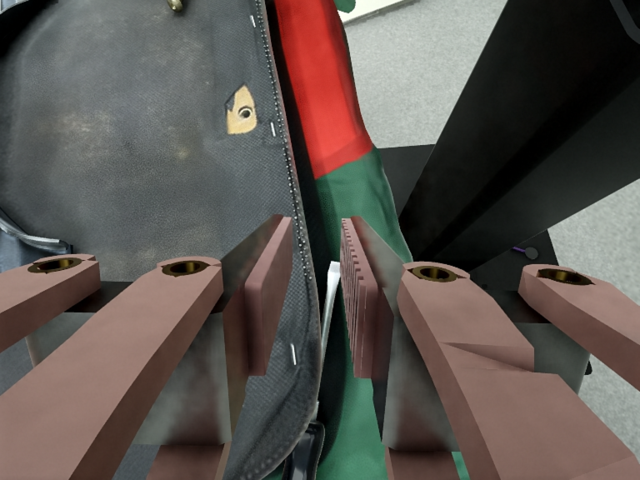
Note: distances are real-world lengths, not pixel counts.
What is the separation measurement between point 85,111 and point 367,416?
0.891 feet

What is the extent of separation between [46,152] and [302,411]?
0.224 metres

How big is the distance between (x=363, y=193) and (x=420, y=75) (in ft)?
4.212

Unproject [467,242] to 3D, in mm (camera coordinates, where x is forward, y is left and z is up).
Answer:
(436, -207, -3)

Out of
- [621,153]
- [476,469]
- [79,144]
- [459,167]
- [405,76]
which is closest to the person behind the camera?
[476,469]

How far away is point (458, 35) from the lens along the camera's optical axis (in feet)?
4.420

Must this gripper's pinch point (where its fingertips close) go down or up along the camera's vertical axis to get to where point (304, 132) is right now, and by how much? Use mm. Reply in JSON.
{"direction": "up", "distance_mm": 94}

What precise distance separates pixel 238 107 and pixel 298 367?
0.164 meters

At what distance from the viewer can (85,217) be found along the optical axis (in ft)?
0.623

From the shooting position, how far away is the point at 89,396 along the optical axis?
2.1 centimetres

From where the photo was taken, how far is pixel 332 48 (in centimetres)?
29.5

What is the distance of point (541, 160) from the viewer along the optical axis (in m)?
0.242

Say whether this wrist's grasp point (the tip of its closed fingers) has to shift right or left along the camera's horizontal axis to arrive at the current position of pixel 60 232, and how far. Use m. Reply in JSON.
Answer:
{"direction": "left", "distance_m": 0.155}

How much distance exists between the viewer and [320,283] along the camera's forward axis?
22.3 centimetres

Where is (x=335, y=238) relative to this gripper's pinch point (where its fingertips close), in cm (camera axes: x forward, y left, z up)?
(12.5, -1.3, 0.3)

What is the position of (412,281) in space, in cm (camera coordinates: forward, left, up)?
(4.1, -1.2, -0.5)

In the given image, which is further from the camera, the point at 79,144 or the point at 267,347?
the point at 79,144

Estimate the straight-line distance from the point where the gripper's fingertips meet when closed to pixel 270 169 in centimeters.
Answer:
9.6

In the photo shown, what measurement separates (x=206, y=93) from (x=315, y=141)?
0.300 ft

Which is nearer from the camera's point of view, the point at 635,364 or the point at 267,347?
the point at 635,364

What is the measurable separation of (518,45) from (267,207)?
0.234 meters

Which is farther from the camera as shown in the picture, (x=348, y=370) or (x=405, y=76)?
(x=405, y=76)

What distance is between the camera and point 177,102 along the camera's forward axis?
20.9cm

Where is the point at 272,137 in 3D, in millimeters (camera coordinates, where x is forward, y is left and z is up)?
(194, 29, 64)

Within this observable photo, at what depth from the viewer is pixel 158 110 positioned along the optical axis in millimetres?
207

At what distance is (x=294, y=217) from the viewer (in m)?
0.179

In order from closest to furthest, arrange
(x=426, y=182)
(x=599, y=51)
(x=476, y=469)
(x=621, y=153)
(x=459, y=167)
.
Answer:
(x=476, y=469), (x=599, y=51), (x=621, y=153), (x=459, y=167), (x=426, y=182)
